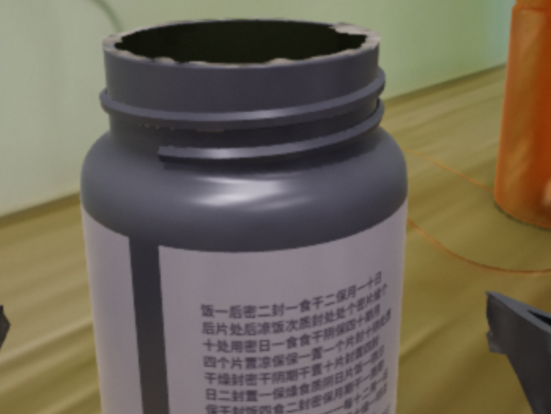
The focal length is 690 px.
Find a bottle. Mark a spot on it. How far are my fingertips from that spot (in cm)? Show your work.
Where the fingertips would meet: pixel (247, 343), depth ≈ 12.2 cm
Bottle: pixel (249, 221), depth ≈ 8.6 cm
Ahead = object depth - fingertip depth = 8.6 - 12.2 = -3.6 cm
Right of the fingertips ≈ 0.1 cm
Down from the fingertips ≈ -2.6 cm
Total distance = √(ahead² + right² + down²) = √((-3.6)² + 0.1² + (-2.6)²) = 4.4 cm
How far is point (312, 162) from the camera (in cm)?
9.1
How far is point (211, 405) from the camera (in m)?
0.094
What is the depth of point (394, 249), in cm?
10.0
